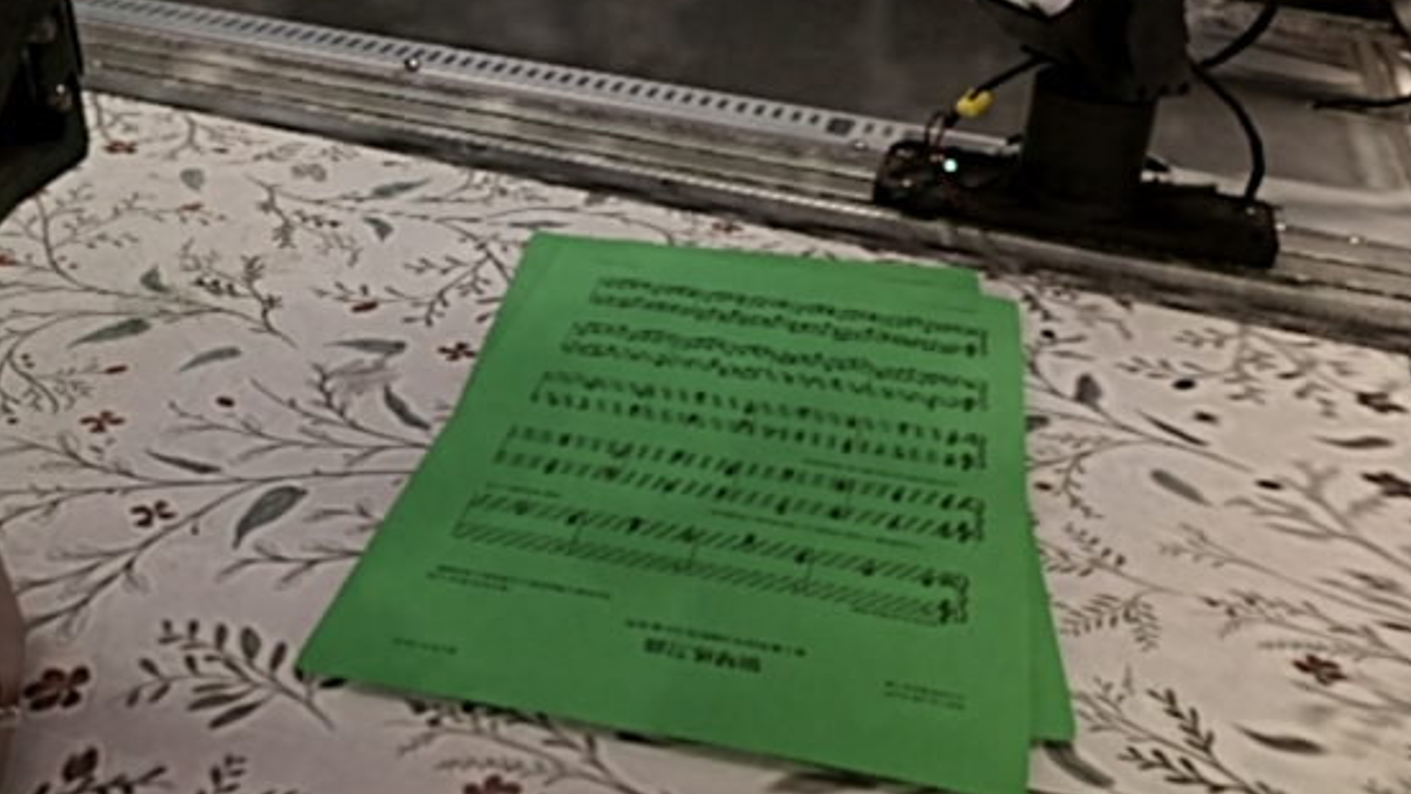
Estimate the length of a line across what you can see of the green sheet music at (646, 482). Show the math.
Real span ≈ 21.0 cm
Opposite edges: (432, 442), (1026, 554)
Apparent span = √((1026 − 432)² + (554 − 442)²) = 604 px
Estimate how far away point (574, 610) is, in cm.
41.4
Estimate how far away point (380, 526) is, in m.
0.443
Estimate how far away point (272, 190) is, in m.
0.667
